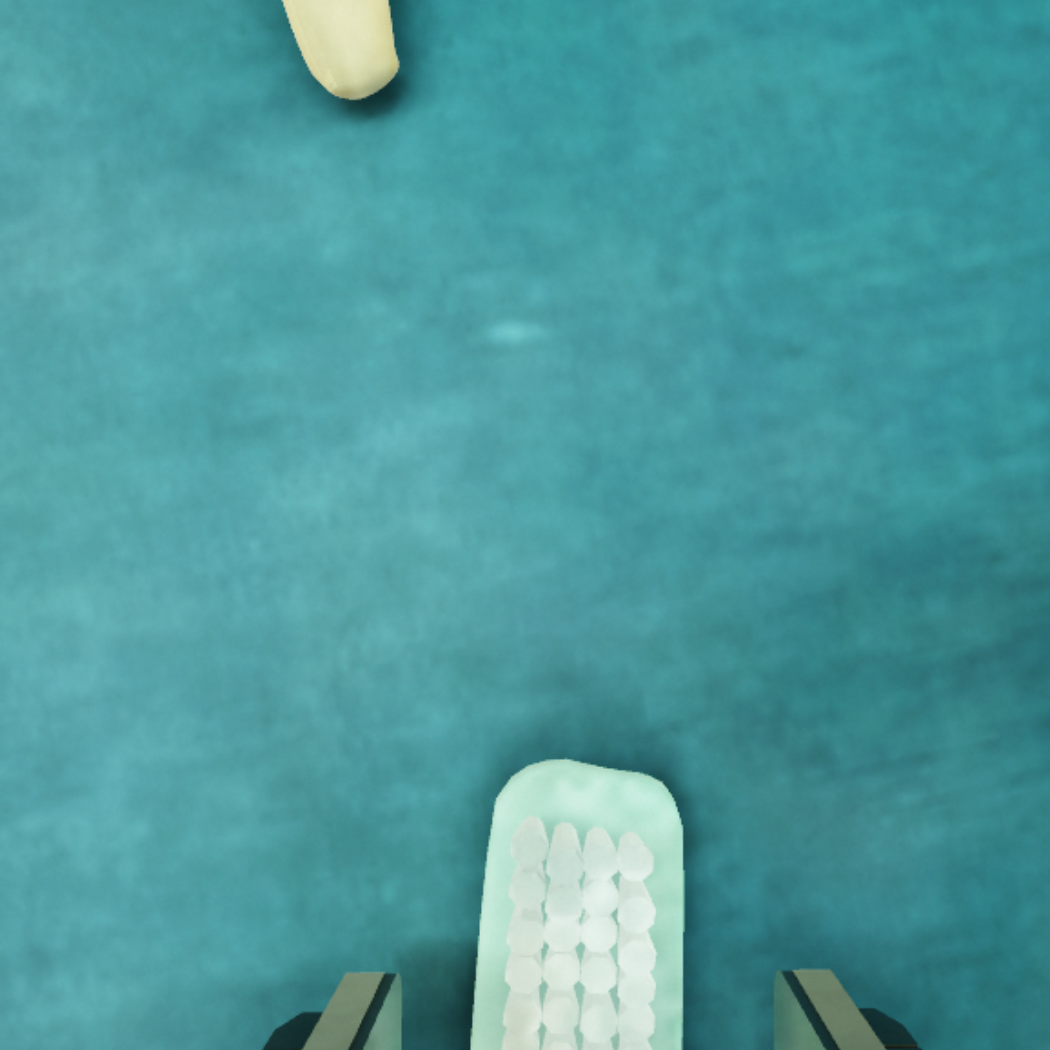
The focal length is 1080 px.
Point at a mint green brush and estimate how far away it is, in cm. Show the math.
Position in the image: (620, 1018)
Endpoints: (481, 921), (683, 921)
Apparent span = 683 - 481 = 202 px
Real span ≈ 2.8 cm
Distance = focal length × real span / apparent span = 1080 × 2.8 / 202 = 15.0 cm
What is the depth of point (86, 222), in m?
0.16
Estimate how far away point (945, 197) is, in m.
0.17
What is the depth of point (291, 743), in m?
0.16
